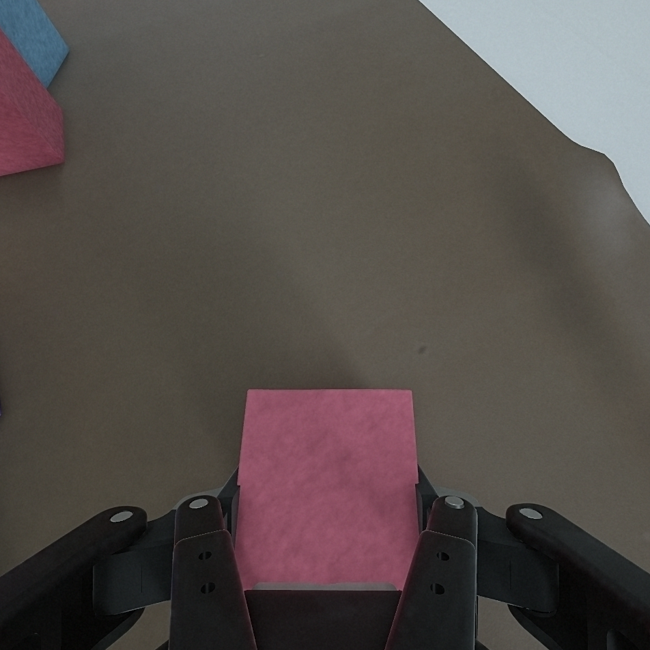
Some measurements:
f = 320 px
Q: Hey, which is nearer the camera, the spot at pixel (535, 577) or the spot at pixel (54, 496)?
A: The spot at pixel (535, 577).
Q: If you measured straight from the spot at pixel (58, 7) to the spot at pixel (54, 496) with a ruler, what would you get?
A: 17.7 inches.
Q: What is the distance between the camera and the spot at pixel (119, 578)?
A: 3.2 inches.
Q: Relative to the camera, is the spot at pixel (58, 7) nearer than the spot at pixel (147, 158)? Write 1 for yes and 0 for no.
A: 0
Q: Would the spot at pixel (281, 44) be farther from the viewpoint than the spot at pixel (580, 269)? Write 1 for yes and 0 for no.
A: 1
Q: dist the spot at pixel (119, 578) to the spot at pixel (281, 44)?
A: 15.3 inches.
